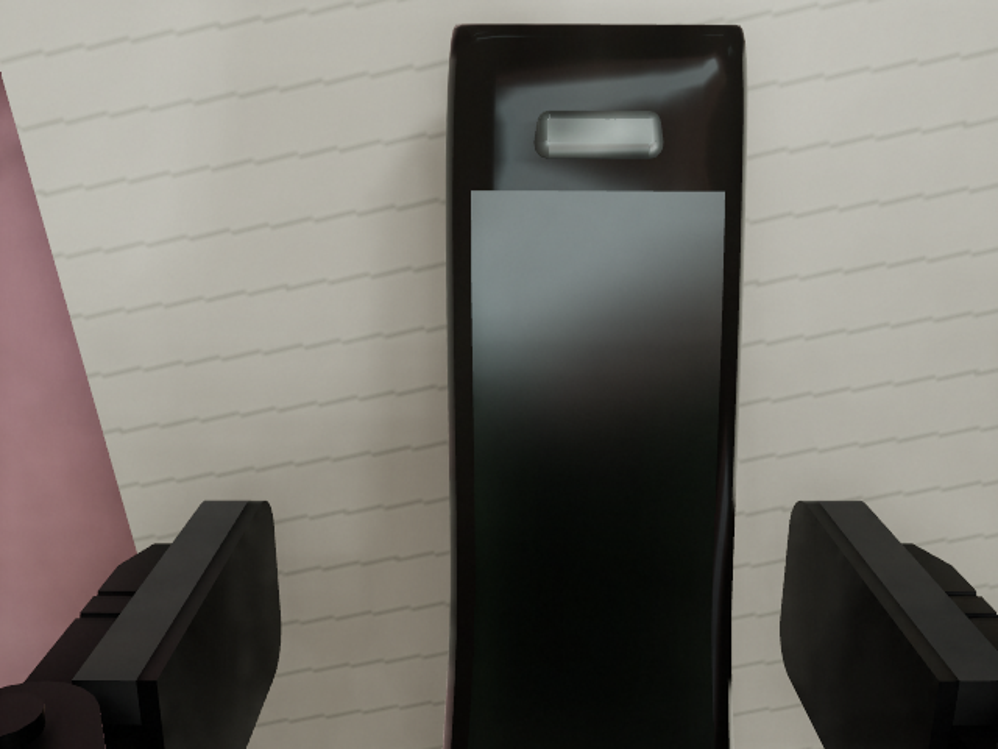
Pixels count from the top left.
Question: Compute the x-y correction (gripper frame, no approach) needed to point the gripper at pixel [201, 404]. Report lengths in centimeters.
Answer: 4.3 centimeters left, 1.4 centimeters up

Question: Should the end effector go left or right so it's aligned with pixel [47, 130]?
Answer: left

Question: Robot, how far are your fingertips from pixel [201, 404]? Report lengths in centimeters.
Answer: 5.0 centimeters

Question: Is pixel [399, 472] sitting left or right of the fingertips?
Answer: left

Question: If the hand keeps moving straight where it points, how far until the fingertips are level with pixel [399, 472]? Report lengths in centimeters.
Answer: 2.2 centimeters

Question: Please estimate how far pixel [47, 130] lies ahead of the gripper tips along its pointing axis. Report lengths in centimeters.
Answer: 2.2 centimeters

